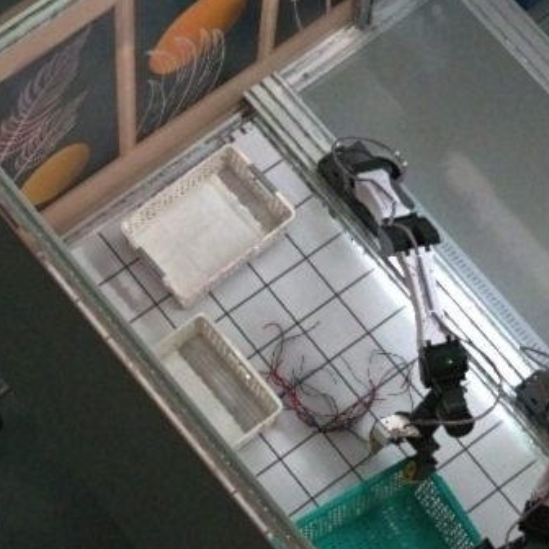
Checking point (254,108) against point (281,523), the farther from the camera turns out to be point (254,108).
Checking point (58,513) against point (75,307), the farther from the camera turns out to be point (58,513).
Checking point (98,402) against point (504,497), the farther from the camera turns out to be point (504,497).
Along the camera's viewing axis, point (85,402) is 3.70m out.
